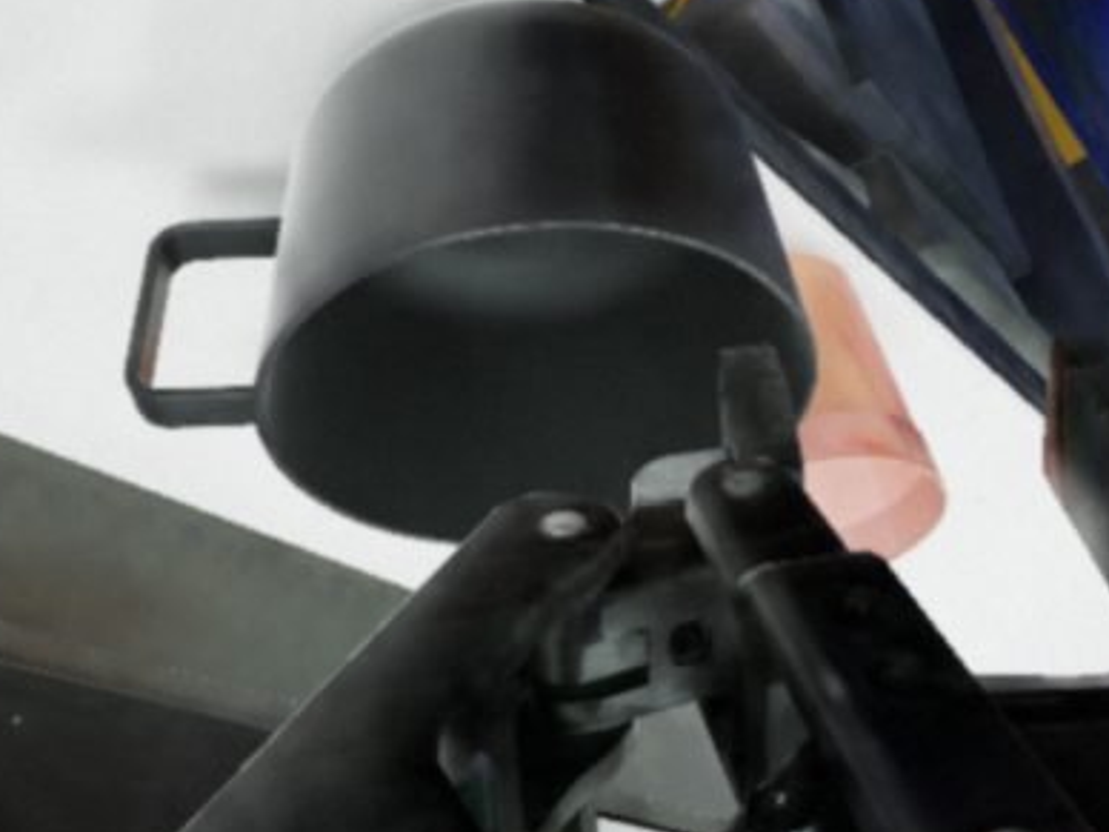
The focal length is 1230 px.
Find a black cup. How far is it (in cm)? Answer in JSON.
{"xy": [575, 318], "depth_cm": 36.7}
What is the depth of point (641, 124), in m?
0.26
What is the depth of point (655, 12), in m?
0.33
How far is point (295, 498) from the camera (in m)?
0.46
